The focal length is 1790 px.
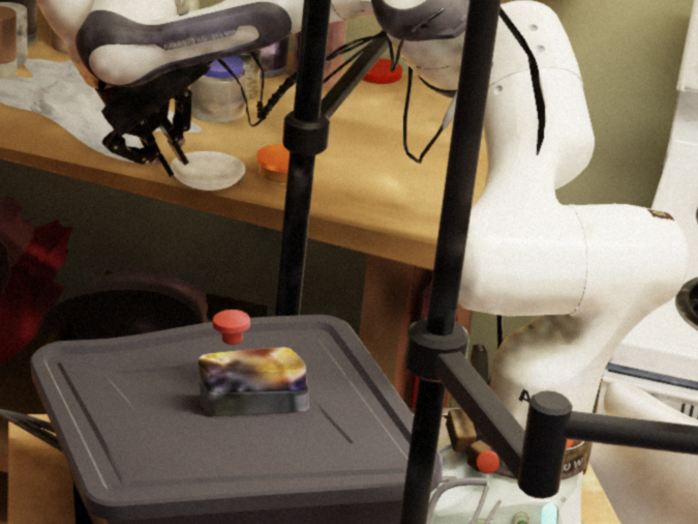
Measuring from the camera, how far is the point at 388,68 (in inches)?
108.95

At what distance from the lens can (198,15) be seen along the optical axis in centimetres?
202.8

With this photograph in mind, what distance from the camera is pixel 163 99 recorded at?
219.0cm

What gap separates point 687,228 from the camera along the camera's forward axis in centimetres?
239.0

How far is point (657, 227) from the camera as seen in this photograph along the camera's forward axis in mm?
1797

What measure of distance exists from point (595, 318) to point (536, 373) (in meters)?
0.083

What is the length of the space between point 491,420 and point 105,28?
85.2 centimetres

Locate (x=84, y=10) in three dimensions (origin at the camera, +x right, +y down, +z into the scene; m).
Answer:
(-0.317, -0.301, 2.136)

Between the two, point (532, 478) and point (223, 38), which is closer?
point (532, 478)

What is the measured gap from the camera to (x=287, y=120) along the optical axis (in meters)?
1.999

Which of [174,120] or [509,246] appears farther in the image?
[174,120]

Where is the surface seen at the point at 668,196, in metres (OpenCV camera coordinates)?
(0.437, -0.090, 2.461)

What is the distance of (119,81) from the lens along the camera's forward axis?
208.0 centimetres

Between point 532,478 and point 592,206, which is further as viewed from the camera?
point 592,206

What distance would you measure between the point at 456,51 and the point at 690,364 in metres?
0.478

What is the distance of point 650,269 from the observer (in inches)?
70.23

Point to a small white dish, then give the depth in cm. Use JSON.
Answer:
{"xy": [208, 172], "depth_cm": 241.6}

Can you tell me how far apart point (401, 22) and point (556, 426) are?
691 millimetres
